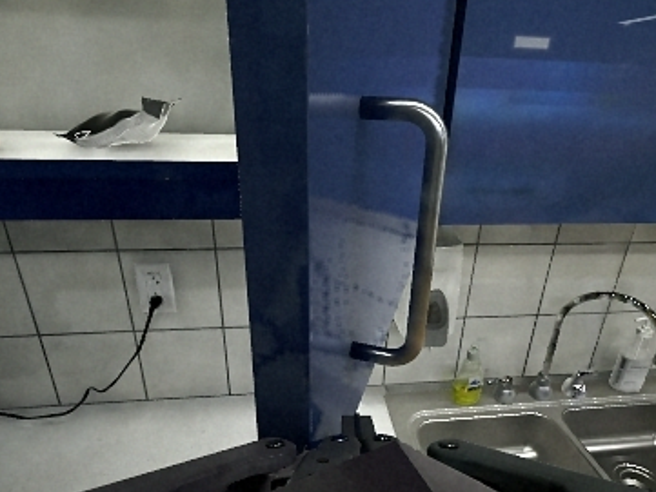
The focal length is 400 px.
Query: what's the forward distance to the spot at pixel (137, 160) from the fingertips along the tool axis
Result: The spot at pixel (137, 160): 28.1 cm.
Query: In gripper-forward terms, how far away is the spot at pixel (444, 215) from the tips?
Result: Roughly 33.6 cm.
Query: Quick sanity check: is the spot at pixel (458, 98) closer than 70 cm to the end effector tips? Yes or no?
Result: yes
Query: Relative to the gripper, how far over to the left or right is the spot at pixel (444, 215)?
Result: Approximately 12.3 cm to the right.
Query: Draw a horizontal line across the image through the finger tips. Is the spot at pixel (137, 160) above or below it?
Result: In the image, the spot at pixel (137, 160) is above the finger tips.
